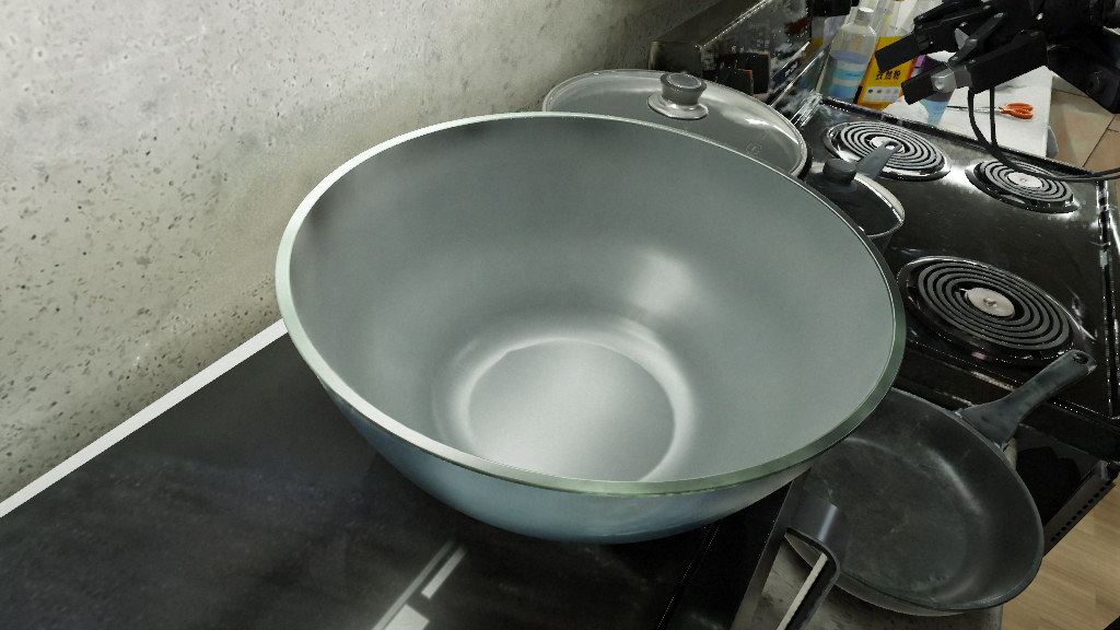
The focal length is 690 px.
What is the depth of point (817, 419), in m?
0.334
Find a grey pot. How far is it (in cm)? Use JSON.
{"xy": [876, 155], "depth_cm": 102.8}
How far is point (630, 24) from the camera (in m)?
0.850
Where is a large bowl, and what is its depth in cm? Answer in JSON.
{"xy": [427, 270], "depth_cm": 43.3}
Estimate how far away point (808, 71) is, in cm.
132.2
